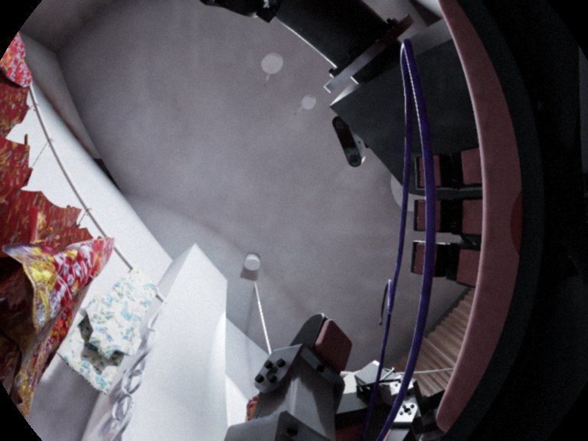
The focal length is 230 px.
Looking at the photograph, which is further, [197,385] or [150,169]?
[150,169]

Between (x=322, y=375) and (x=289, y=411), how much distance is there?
0.132 feet

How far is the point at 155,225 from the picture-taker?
1628mm

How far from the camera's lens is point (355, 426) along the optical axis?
0.182 m

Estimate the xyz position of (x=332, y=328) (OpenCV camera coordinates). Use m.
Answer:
(0.019, 0.053, 0.103)

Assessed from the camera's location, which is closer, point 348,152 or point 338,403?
point 338,403

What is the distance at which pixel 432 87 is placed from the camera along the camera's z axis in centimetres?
21.5

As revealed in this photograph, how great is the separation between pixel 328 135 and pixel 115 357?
1.933m

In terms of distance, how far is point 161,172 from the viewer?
1.562 meters

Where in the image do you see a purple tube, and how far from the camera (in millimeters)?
(423, 311), 83 millimeters

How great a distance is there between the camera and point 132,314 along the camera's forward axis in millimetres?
575

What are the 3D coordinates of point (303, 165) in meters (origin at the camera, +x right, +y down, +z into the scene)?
(0.077, -0.442, 1.824)

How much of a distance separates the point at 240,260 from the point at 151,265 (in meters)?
0.725

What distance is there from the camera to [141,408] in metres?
0.381

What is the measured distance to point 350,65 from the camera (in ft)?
0.893

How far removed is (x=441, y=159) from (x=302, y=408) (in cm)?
17.8

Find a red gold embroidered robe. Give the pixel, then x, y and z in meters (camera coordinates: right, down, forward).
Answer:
(50, 281), at (-0.324, 0.081, 0.174)

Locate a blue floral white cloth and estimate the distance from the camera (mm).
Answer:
[102,357], 383 mm

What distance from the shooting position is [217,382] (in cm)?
78.3

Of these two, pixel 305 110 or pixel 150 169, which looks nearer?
pixel 150 169
